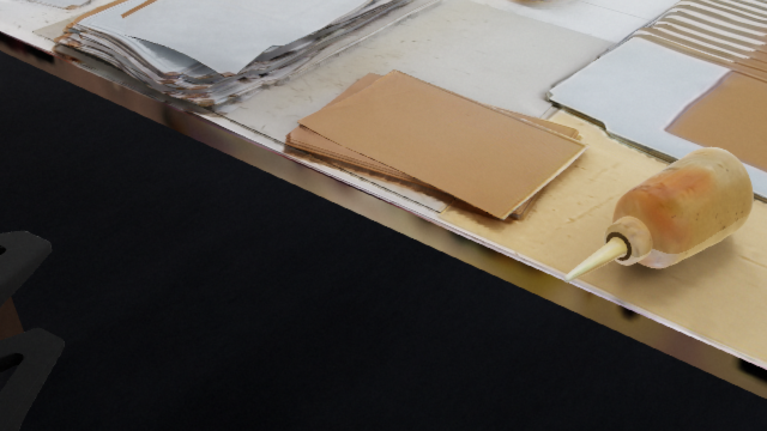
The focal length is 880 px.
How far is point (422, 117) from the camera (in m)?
0.769
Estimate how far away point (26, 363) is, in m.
0.320
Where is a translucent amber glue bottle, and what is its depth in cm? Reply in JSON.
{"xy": [705, 206], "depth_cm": 59.9}
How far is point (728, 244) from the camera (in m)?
0.648
